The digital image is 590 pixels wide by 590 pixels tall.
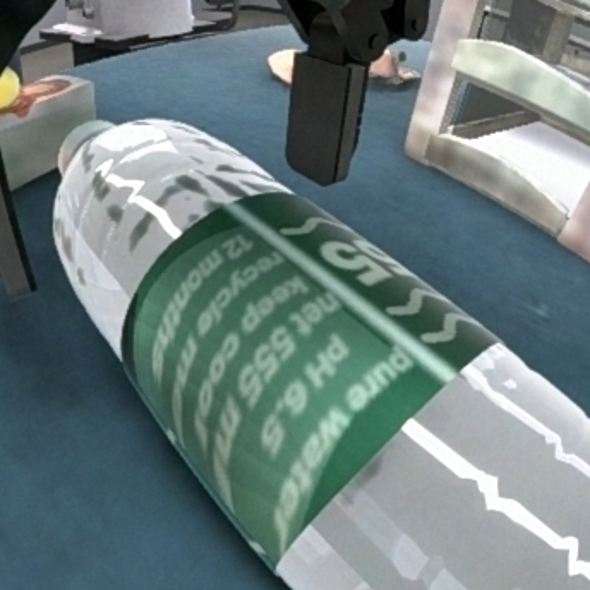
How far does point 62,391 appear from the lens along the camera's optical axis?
0.405ft

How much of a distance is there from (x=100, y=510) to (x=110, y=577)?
1.8 centimetres

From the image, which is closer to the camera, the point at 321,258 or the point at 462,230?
the point at 321,258

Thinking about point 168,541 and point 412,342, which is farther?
point 168,541

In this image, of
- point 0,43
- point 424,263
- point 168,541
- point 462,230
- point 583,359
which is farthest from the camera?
point 462,230

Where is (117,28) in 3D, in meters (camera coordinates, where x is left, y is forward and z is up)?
(0.214, 0.464, 0.321)

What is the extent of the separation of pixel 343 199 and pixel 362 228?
26mm

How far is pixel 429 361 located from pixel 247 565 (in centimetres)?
6.8

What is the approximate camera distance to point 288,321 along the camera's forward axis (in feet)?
0.232

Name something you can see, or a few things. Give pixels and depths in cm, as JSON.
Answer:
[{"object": "clear water bottle", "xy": [215, 313], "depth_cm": 7.6}]

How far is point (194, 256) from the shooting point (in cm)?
8.2

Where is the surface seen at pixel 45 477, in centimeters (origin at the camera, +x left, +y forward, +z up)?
(6.5, 10.2, -4.8)

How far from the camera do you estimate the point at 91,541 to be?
9.3cm

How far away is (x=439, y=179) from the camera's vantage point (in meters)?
0.257

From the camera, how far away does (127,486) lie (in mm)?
105

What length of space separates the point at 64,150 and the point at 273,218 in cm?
11.2

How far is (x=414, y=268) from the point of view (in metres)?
0.187

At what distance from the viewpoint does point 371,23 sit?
0.104m
